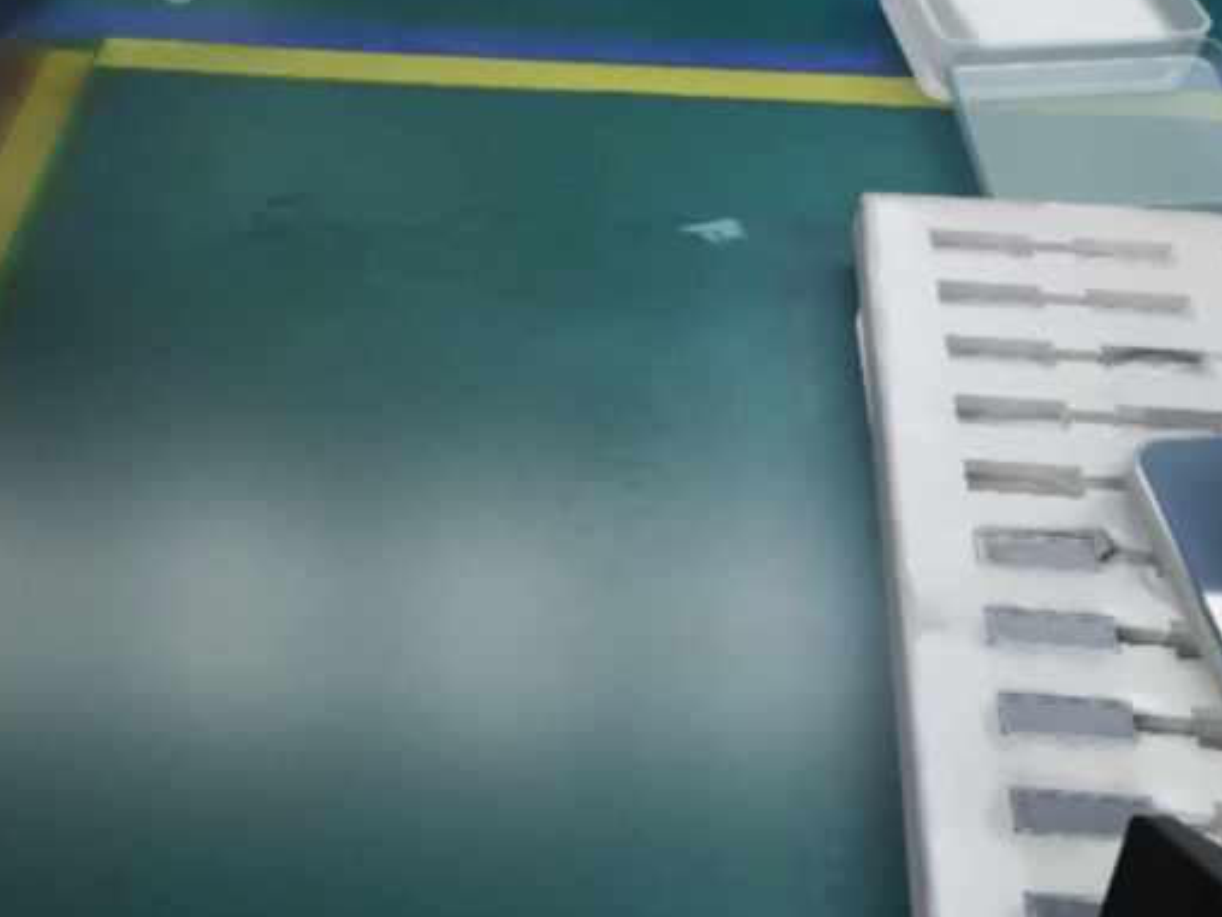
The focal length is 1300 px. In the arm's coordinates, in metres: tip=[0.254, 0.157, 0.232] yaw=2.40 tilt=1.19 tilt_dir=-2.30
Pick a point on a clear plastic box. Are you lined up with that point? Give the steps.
Clear plastic box: at (1165, 111)
Going straight down, the gripper lands: below the picture
Offset right in the picture ≈ 0.185 m
Offset up in the picture ≈ 0.286 m
Picture right, in the arm's axes = (cos(yaw), sin(yaw)) = (cos(2.40), sin(2.40)) = (-0.737, 0.675)
Picture up, in the arm's axes = (-sin(yaw), cos(yaw)) = (-0.675, -0.737)
Move = offset right * picture right + offset up * picture up = 0.185 * (-0.737, 0.675) + 0.286 * (-0.675, -0.737) = (-0.329, -0.086) m
Goal = tip + move = (0.254, 0.157) + (-0.329, -0.086) = (-0.075, 0.071) m
Distance to move = sqrt((-0.329)^2 + (-0.086)^2) = 0.340 m
Lined up (within 0.02 m)? 0.340 >= 0.02, so no
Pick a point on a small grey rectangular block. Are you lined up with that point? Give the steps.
Small grey rectangular block: at (1105, 641)
Going straight down, the gripper lands: below the picture
Offset right in the picture ≈ 0.113 m
Offset up in the picture ≈ 0.094 m
Picture right, in the arm's axes = (cos(yaw), sin(yaw)) = (cos(2.40), sin(2.40)) = (-0.737, 0.675)
Picture up, in the arm's axes = (-sin(yaw), cos(yaw)) = (-0.675, -0.737)
Move = offset right * picture right + offset up * picture up = 0.113 * (-0.737, 0.675) + 0.094 * (-0.675, -0.737) = (-0.147, 0.007) m
Goal = tip + move = (0.254, 0.157) + (-0.147, 0.007) = (0.107, 0.164) m
Distance to move = sqrt((-0.147)^2 + 0.007^2) = 0.147 m
Lined up (within 0.02 m)? 0.147 >= 0.02, so no
